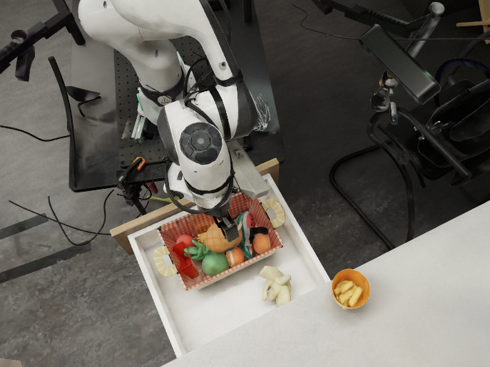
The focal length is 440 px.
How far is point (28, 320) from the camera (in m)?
1.788
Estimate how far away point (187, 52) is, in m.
1.389
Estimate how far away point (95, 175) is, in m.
1.225
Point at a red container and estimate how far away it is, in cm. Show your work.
Position in the image: (190, 265)
Endpoints: (176, 244), (193, 278)
Apparent size = sqrt((193 - 176)^2 + (278 - 244)^2) = 38 px
True size ≈ 9.6 cm
Distance from the camera = focal length * true size / apparent size = 440 * 9.6 / 38 = 111.2 cm
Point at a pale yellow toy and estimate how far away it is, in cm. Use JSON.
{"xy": [282, 295], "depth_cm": 108.2}
